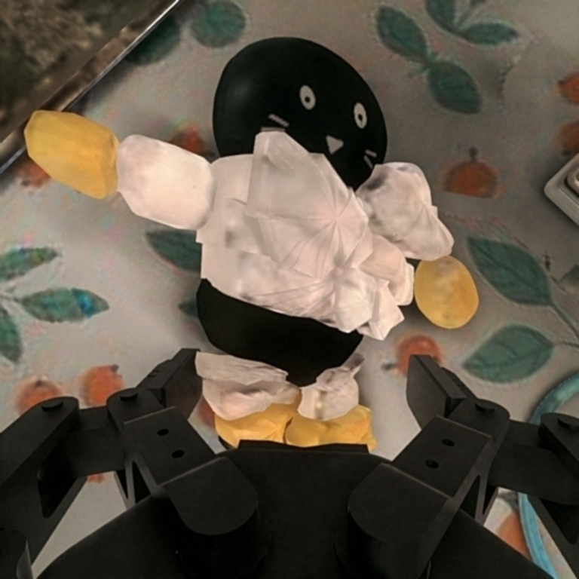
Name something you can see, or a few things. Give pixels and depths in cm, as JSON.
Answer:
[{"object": "black white plush toy", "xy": [310, 149], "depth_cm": 12.5}]

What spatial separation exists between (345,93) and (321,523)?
0.437ft

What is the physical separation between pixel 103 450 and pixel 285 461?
54 mm

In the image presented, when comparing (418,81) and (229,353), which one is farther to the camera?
(418,81)

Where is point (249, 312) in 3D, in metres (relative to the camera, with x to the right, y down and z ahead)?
(-0.014, 0.008, 0.118)

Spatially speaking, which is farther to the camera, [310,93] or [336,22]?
[336,22]

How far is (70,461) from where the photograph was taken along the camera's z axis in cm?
9.4

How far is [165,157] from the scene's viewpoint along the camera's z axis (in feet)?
0.39

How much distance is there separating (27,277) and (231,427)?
0.14m

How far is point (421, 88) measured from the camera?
0.638 feet

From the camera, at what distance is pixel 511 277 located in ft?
0.59

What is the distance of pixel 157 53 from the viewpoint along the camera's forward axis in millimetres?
200

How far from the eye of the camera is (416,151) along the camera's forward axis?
0.19 meters

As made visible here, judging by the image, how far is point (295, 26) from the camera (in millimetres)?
201

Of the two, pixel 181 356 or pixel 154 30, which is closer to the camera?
pixel 181 356

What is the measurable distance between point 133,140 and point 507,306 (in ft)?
0.61

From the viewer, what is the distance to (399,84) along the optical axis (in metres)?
0.20

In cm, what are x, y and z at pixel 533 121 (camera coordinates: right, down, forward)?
(13.3, -9.2, 19.1)
